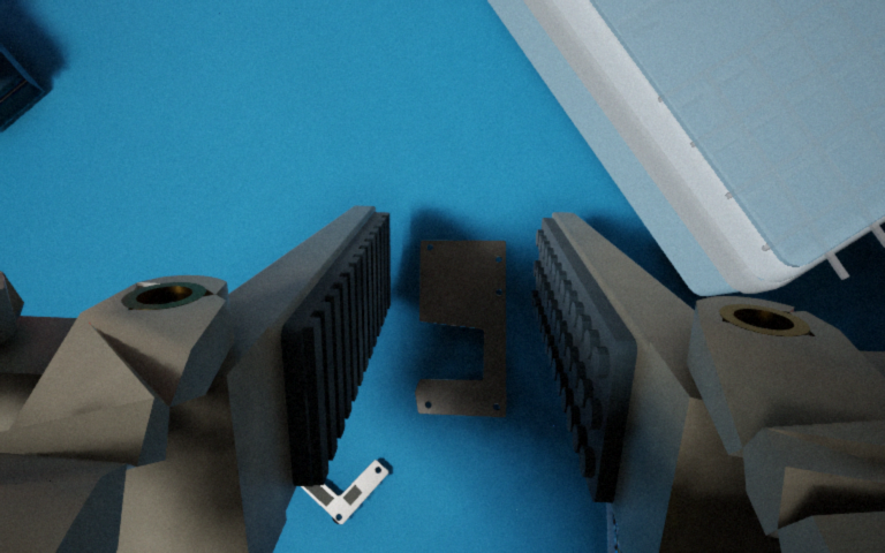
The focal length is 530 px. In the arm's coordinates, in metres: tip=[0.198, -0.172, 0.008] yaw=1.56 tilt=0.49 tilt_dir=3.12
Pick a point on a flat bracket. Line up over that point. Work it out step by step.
Flat bracket: pixel (453, 296)
Going straight down, the gripper lands at: (460, 276)
Gap right in the image ~ -0.002 m
Gap up in the image ~ -0.005 m
Image right, in the arm's axes = (cos(yaw), sin(yaw)) = (cos(1.56), sin(1.56)) = (0.011, 1.000)
Image up, in the arm's axes = (-sin(yaw), cos(yaw)) = (-1.000, 0.011)
Move = gap right * image right + gap up * image up = -0.002 * (0.011, 1.000) + (-0.005) * (-1.000, 0.011) = (0.005, -0.002) m
New position = tip + move = (0.198, -0.172) + (0.005, -0.002) = (0.203, -0.174) m
Length of the move = sqrt(0.005**2 + (-0.002)**2) = 0.005 m
Lined up already (within 0.02 m)? 0.005 < 0.02, so yes
